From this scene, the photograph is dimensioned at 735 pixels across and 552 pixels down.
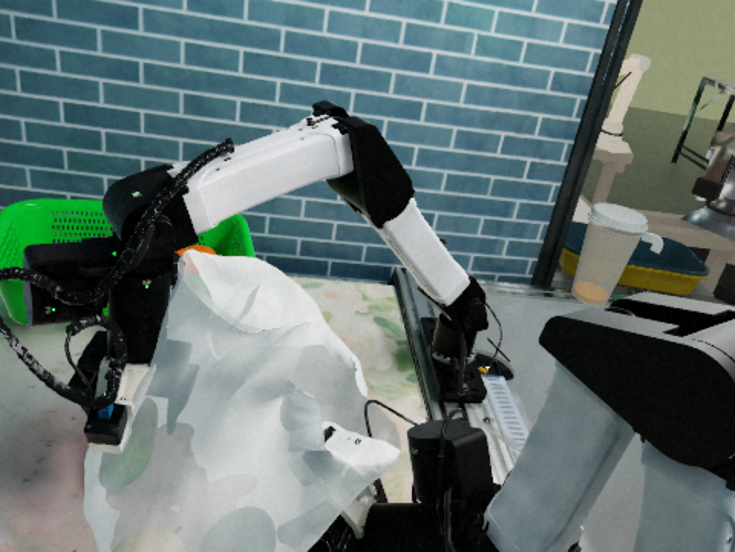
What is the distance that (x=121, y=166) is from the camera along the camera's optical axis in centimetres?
112.0

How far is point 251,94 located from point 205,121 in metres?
0.092

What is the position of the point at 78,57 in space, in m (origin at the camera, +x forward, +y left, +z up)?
(1.032, 0.453, 0.343)

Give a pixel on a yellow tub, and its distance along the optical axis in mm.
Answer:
(650, 279), 1326 mm

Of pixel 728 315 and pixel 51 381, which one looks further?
pixel 51 381

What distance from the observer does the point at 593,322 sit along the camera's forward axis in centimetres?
35.7

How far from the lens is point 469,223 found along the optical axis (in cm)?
123.1

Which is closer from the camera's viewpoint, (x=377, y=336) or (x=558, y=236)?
(x=377, y=336)

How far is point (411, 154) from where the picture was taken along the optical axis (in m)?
1.151

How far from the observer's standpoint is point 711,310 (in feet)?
1.213

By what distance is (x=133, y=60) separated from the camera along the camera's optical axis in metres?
1.039

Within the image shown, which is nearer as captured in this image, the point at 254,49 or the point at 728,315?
the point at 728,315

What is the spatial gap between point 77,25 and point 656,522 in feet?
3.391

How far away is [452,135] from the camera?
1142mm

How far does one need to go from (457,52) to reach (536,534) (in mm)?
838

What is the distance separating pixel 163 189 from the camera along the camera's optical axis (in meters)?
0.597

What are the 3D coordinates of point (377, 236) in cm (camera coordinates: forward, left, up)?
(122.7, -2.0, 7.5)

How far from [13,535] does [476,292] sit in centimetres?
60.6

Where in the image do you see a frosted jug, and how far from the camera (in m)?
[593, 273], 1.213 m
